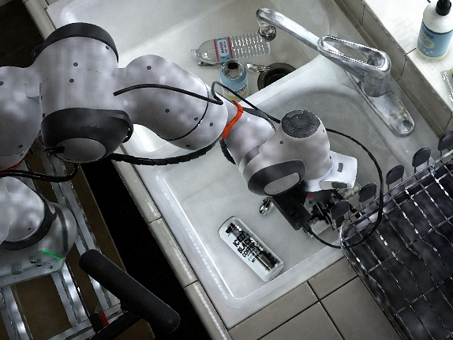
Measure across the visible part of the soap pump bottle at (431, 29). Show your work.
True size ≈ 6.1 cm
Edges: (420, 27), (452, 34)
Size in the image = √((452 − 420)² + (34 − 27)²) = 33 px
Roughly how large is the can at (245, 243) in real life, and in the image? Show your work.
True size ≈ 16.5 cm
Edges: (224, 222), (277, 275)
Size in the image = √((277 − 224)² + (275 − 222)²) = 75 px
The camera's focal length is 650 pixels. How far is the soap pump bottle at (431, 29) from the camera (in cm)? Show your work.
Depth = focal length × true size ÷ size in the image = 650 × 6.1 ÷ 33 = 120.2 cm
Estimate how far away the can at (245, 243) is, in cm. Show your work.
Depth = focal length × true size ÷ size in the image = 650 × 16.5 ÷ 75 = 143.0 cm
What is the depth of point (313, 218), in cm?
142.9
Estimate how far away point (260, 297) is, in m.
1.229
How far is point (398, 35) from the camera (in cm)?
131.3
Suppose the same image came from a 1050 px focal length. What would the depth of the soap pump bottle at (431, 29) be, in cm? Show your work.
Depth = focal length × true size ÷ size in the image = 1050 × 6.1 ÷ 33 = 194.1 cm
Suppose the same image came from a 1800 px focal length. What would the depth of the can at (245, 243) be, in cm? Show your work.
Depth = focal length × true size ÷ size in the image = 1800 × 16.5 ÷ 75 = 396.0 cm
